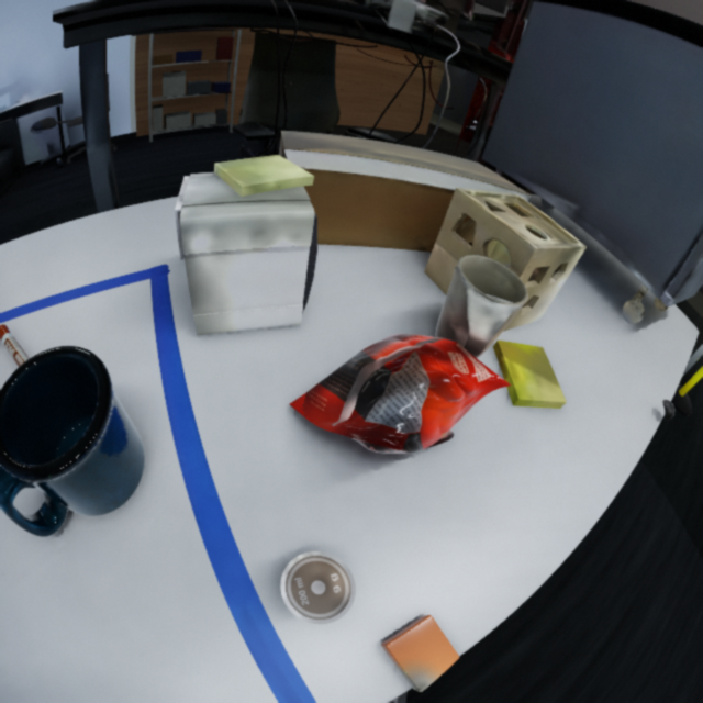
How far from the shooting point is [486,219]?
14.55 inches

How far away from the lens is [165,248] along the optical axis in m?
0.432

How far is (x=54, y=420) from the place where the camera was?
20.6 centimetres

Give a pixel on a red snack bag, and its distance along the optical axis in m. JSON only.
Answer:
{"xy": [408, 410], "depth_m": 0.242}

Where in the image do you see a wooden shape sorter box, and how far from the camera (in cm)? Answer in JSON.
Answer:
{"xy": [547, 276], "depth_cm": 38.3}

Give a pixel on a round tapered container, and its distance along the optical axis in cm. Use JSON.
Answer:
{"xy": [493, 288], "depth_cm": 37.2}

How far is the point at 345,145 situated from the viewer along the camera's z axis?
45.8cm

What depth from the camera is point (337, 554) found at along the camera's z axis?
0.226 m

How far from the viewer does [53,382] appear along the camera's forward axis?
194 mm

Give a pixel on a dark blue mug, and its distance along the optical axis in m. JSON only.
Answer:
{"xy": [58, 389], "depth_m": 0.201}

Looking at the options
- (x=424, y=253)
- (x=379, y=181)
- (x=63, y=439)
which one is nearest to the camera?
(x=63, y=439)

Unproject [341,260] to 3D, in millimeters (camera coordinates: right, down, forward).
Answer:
(-15, -128, 477)

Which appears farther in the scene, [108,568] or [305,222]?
[305,222]

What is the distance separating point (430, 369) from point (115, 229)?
20.97 inches

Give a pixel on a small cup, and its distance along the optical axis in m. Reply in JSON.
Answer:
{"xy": [313, 600], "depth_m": 0.164}

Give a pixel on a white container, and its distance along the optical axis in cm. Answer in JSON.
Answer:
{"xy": [229, 268], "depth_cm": 29.2}

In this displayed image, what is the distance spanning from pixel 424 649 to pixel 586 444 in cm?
29.6

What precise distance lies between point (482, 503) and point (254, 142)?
4.888 feet

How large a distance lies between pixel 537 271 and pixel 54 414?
0.603m

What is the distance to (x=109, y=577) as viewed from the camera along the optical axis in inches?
6.70

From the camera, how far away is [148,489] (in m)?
0.226

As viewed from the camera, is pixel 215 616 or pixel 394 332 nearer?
pixel 215 616

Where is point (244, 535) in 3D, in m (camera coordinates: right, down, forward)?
(-0.079, 0.136, 0.222)
